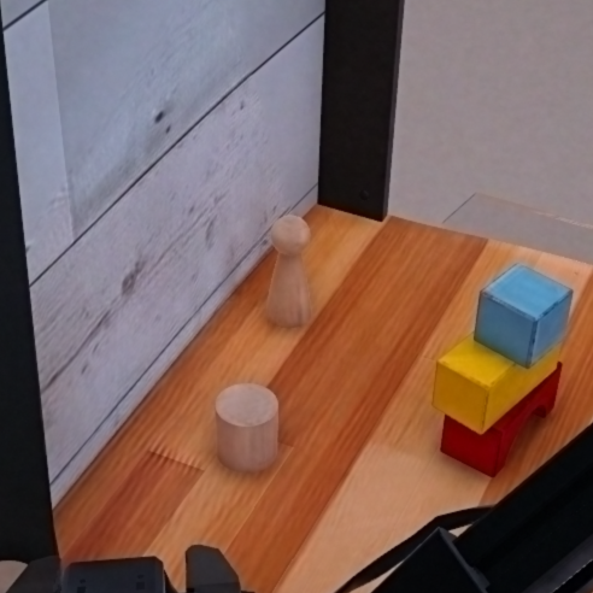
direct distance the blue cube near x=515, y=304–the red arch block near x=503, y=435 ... 6 cm.
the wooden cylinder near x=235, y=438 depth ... 58 cm.
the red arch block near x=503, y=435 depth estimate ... 58 cm.
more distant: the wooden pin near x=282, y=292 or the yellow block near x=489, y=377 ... The wooden pin.
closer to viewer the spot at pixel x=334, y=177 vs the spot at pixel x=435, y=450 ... The spot at pixel x=435, y=450.
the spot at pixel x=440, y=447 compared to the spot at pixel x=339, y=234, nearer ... The spot at pixel x=440, y=447.
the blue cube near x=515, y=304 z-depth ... 56 cm.
